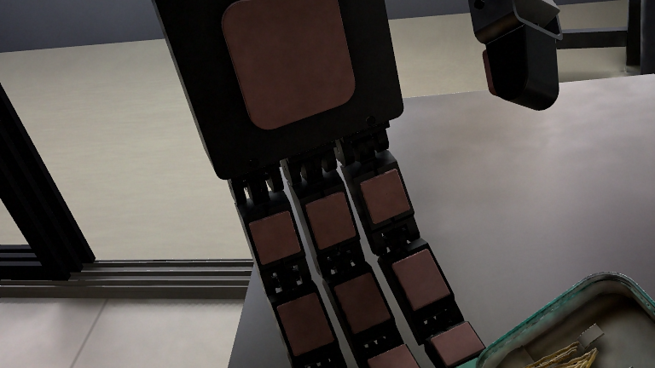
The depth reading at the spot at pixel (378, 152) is 40 centimeters.
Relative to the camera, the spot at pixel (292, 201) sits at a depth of 59 centimeters.
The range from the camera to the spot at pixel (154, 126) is 216 centimeters.
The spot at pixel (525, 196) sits 54 centimeters from the camera.
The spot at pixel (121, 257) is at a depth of 169 centimeters.
